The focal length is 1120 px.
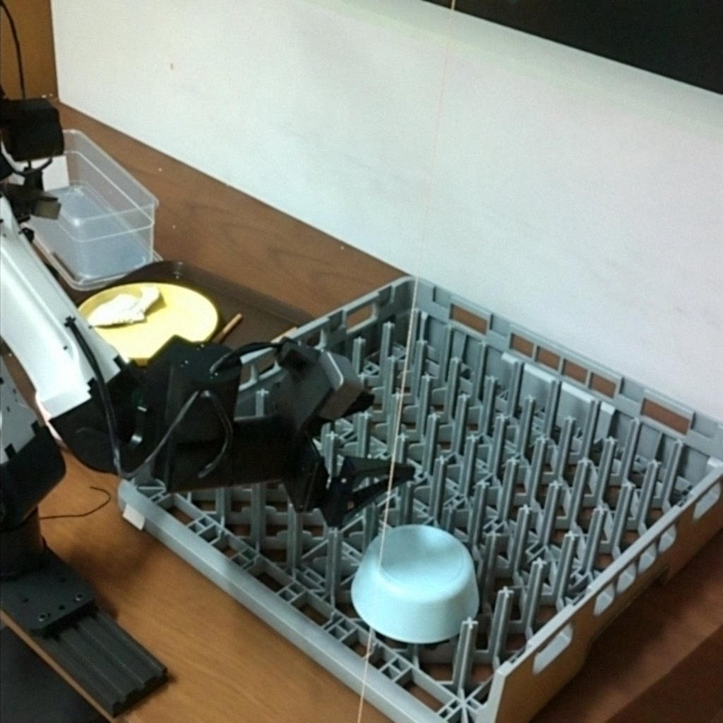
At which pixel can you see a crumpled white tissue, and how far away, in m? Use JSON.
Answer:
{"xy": [109, 315], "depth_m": 1.484}

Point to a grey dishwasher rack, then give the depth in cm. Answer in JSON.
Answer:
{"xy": [701, 488], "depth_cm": 112.8}

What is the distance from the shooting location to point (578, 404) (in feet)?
4.391

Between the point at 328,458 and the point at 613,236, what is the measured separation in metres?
0.482

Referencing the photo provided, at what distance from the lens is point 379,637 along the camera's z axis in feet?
3.515

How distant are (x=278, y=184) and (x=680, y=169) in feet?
2.361

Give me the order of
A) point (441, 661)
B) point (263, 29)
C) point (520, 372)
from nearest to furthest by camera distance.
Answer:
point (441, 661) < point (520, 372) < point (263, 29)

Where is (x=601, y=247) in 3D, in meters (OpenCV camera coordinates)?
(0.303, -0.144, 1.419)

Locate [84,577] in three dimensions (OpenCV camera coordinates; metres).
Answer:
(-0.275, 0.215, 1.114)

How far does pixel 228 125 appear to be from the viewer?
1842 mm

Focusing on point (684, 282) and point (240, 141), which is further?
point (240, 141)

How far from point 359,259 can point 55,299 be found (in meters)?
0.848

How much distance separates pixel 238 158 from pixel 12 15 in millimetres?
540

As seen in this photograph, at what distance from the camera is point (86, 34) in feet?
6.641

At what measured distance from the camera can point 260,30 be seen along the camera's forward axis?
5.593ft

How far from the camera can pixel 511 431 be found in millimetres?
1324

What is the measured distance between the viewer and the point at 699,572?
117.4 cm

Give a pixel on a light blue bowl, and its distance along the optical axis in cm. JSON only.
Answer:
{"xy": [434, 607], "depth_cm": 98.9}

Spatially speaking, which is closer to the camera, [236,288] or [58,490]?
[58,490]

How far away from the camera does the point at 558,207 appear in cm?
144.2
